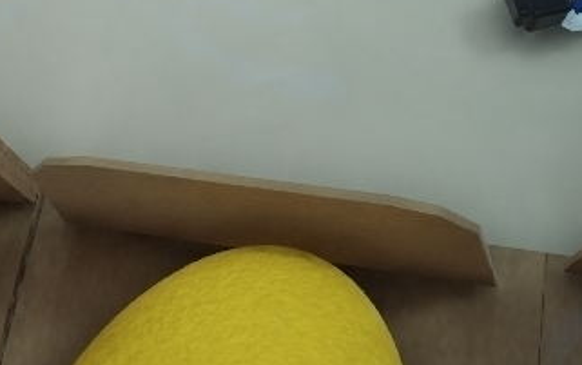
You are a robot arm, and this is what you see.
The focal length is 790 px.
how far away is the surface at [523, 89] from the camera in this shot
Give it in inches.

The depth is 6.4 inches.

Does the surface at [145, 102] or the surface at [258, 349] sit farther from the camera?

Farther: the surface at [145, 102]

how far apart the surface at [499, 295] and the surface at [390, 175]
Give it in inches.

Best guess: 1.2 inches.

